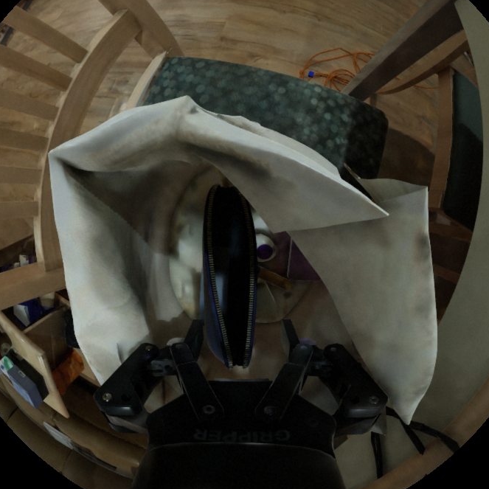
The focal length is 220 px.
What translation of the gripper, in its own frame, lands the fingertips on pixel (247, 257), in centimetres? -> 0.5 right, 3.3 up and 11.3 forward
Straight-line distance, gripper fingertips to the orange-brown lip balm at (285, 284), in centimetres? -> 13.8
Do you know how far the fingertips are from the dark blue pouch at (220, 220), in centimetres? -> 15.3
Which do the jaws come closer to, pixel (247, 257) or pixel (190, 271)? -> pixel (247, 257)
